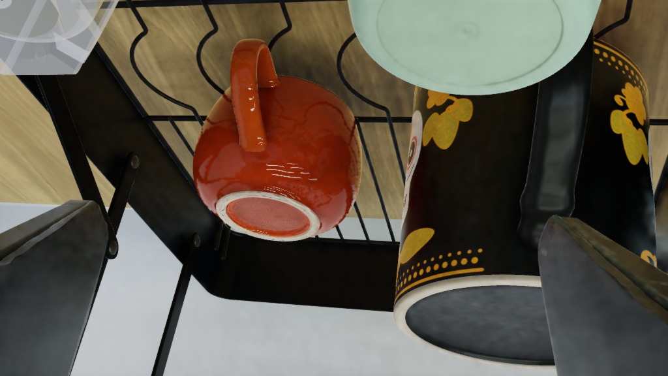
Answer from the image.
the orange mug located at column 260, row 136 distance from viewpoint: 34.3 centimetres
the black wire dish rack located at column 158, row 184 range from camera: 45.3 centimetres
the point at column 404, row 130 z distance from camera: 44.8 centimetres
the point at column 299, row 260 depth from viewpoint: 54.0 centimetres
